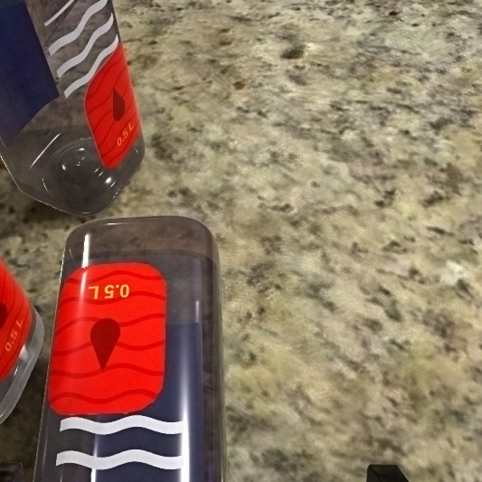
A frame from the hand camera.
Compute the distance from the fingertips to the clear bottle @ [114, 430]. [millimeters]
28 millimeters
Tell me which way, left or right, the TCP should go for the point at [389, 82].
right
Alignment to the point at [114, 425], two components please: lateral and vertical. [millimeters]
23 millimeters left and 9 millimeters up
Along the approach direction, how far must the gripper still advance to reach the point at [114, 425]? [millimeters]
15 millimeters
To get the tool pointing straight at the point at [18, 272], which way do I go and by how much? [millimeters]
82 millimeters left and 38 millimeters up
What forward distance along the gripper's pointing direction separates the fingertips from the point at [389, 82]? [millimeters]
178 millimeters
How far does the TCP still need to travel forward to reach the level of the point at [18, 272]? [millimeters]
127 millimeters
